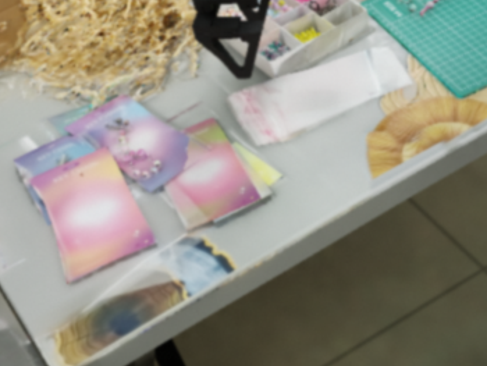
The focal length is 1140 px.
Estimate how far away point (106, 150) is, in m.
1.184
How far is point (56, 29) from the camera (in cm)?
132.7
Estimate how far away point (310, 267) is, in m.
2.044
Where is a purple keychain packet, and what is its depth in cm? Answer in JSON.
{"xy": [160, 157], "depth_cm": 119.0}
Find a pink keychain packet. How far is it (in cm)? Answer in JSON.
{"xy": [86, 212], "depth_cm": 113.9}
